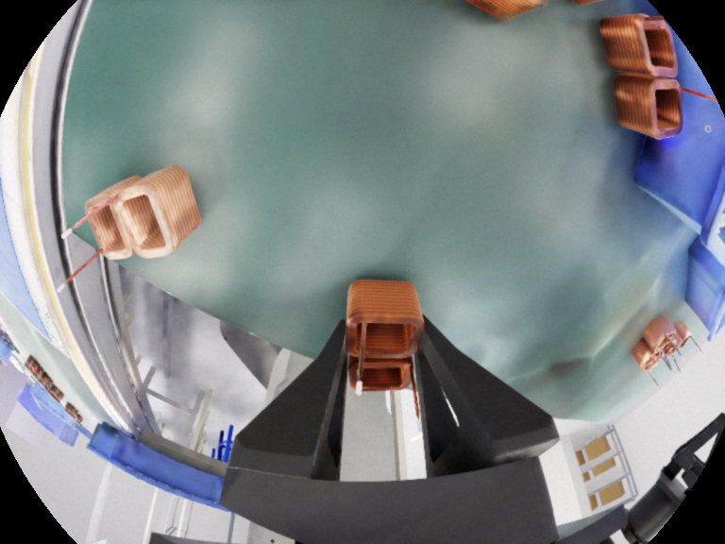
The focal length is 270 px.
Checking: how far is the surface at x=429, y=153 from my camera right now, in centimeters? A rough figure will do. 9
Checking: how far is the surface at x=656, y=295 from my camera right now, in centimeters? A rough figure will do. 13
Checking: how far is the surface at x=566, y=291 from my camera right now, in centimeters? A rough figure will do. 12
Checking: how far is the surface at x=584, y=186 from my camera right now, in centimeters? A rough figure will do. 9
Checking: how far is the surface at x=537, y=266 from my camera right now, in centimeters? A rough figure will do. 11
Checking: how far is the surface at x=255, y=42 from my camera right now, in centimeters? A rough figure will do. 6
